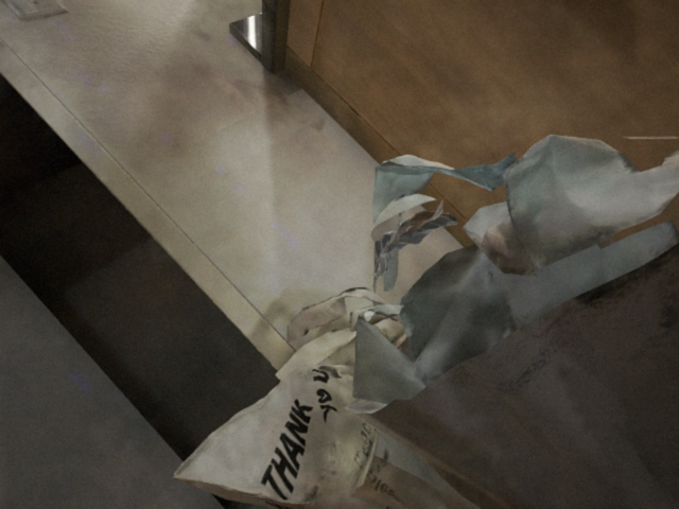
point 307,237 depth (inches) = 19.5
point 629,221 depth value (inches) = 5.1
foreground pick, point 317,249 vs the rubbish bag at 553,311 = rubbish bag at 553,311
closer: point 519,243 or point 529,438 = point 529,438
